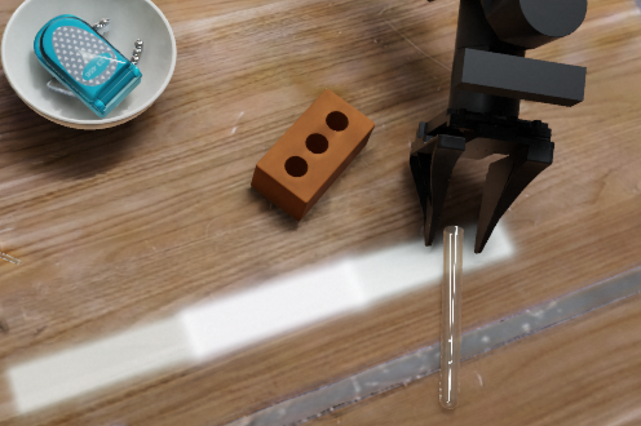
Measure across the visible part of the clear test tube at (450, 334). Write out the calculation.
Physical span: about 15.3 cm
Edges: (449, 408), (453, 225)
Span in pixels = sqrt((453 - 449)^2 + (408 - 225)^2) = 183 px
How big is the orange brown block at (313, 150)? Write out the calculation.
Physical span: about 10.7 cm
Edges: (270, 201), (352, 106)
Span in pixels = sqrt((352 - 270)^2 + (201 - 106)^2) = 125 px
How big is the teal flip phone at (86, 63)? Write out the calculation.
Physical span: about 8.8 cm
Edges: (43, 25), (124, 98)
Span in pixels = sqrt((124 - 43)^2 + (98 - 25)^2) = 109 px
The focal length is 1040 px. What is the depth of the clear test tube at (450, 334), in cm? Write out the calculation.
Depth = focal length * physical span / span in pixels = 1040 * 15.3 / 183 = 87.0 cm
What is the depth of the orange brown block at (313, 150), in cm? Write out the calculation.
Depth = focal length * physical span / span in pixels = 1040 * 10.7 / 125 = 89.0 cm
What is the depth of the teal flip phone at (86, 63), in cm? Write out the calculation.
Depth = focal length * physical span / span in pixels = 1040 * 8.8 / 109 = 84.0 cm
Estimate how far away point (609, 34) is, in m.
1.007
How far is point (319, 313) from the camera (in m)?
0.836
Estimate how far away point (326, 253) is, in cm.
86.1
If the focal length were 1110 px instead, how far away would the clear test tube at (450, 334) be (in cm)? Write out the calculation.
Depth = focal length * physical span / span in pixels = 1110 * 15.3 / 183 = 92.8 cm
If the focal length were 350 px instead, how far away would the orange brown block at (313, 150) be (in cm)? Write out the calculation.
Depth = focal length * physical span / span in pixels = 350 * 10.7 / 125 = 30.0 cm
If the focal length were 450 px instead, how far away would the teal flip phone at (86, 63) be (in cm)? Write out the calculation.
Depth = focal length * physical span / span in pixels = 450 * 8.8 / 109 = 36.3 cm
